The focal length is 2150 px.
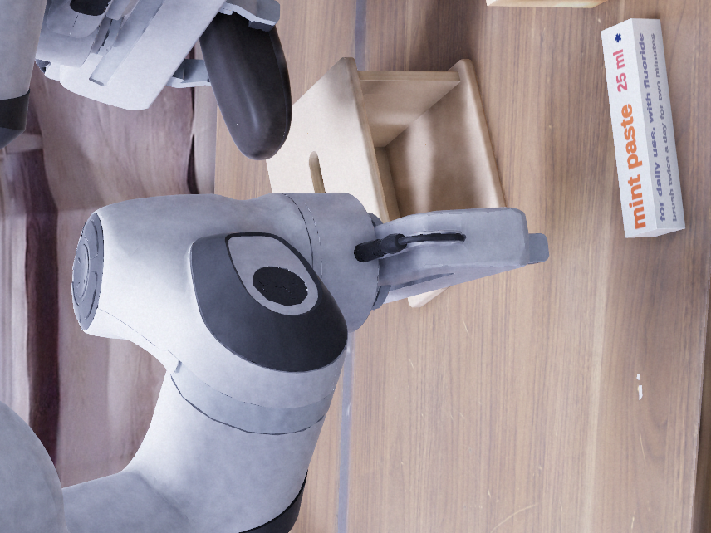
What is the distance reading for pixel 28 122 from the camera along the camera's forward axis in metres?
1.891

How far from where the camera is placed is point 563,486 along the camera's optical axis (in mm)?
1536

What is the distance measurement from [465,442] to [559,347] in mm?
151

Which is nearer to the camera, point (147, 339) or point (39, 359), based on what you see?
point (147, 339)

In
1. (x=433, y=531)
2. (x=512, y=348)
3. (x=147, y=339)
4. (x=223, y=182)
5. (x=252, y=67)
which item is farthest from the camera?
(x=223, y=182)

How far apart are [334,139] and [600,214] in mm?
218

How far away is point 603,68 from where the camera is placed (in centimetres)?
147.8

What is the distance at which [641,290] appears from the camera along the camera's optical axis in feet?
4.752

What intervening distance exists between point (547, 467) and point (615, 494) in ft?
0.272

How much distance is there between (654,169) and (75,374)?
714 millimetres

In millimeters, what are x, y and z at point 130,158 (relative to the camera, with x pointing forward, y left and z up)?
(1969, 207, 99)

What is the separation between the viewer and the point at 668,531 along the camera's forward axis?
56.34 inches

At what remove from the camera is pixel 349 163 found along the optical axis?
1567 mm

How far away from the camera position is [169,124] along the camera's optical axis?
6.528 ft

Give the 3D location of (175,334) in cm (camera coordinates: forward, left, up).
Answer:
(119.7, 10.0, -3.8)

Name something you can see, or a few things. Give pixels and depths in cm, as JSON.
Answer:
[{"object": "dark elongated rounded case", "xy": [253, 109], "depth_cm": 148.3}]

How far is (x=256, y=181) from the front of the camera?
1950mm

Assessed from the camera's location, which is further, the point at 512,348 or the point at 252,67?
the point at 512,348
